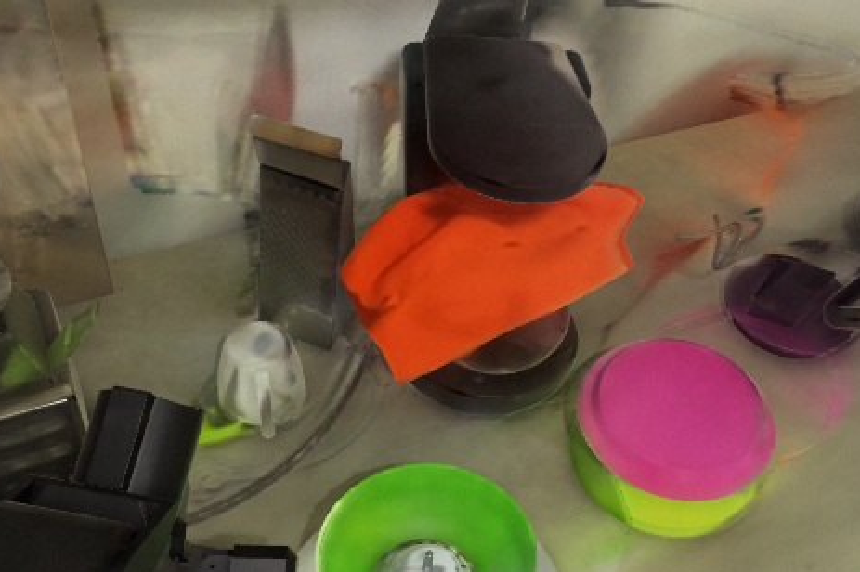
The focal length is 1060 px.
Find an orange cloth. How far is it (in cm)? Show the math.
Location: (496, 277)
Opposite edges: (356, 315), (623, 184)
Apparent size = sqrt((623 - 356)**2 + (315 - 184)**2) = 297 px
Physical size ~ 25.9 cm
Distance = focal length * physical size / apparent size = 1060 * 25.9 / 297 = 92.4 cm
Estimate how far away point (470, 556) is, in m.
0.83
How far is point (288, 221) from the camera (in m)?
0.91
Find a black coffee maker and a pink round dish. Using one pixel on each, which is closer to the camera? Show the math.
Black coffee maker: at (472, 117), depth ~ 81.7 cm
Pink round dish: at (654, 405), depth ~ 91.5 cm
Depths: 81.7 < 91.5
Closer: black coffee maker
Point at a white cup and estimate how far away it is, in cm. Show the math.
Location: (264, 402)
Opposite edges: (261, 321), (261, 434)
Apparent size = 434 - 321 = 113 px
Physical size ~ 9.6 cm
Distance = focal length * physical size / apparent size = 1060 * 9.6 / 113 = 90.1 cm
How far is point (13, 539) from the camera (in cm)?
47.3
